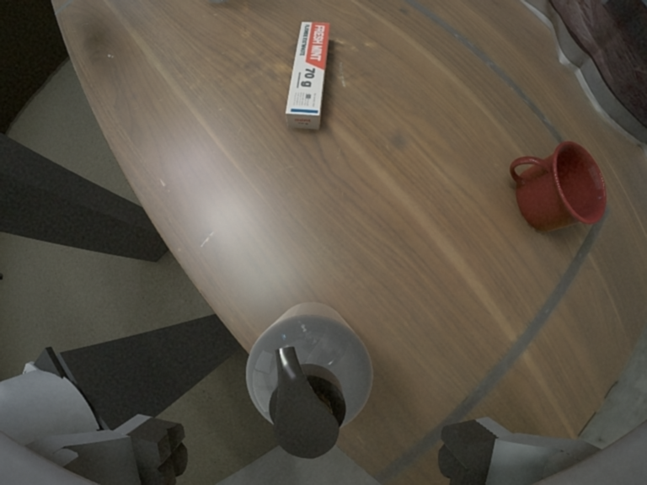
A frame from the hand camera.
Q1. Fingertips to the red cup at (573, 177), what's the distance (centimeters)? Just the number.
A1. 38.6

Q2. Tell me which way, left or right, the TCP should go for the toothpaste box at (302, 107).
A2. left

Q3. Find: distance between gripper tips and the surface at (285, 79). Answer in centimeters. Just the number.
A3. 35.4

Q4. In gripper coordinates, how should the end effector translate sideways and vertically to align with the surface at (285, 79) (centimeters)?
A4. 3.5 to the left / 28.6 up

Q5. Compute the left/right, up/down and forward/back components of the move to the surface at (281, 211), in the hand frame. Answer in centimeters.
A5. 3.2 to the left / 12.3 up / 20.6 forward

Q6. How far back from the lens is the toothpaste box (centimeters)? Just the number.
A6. 28.0

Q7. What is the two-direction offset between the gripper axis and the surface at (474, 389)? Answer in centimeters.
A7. 17.4 to the right / 6.8 down

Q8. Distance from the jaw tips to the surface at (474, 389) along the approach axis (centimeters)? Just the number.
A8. 20.6

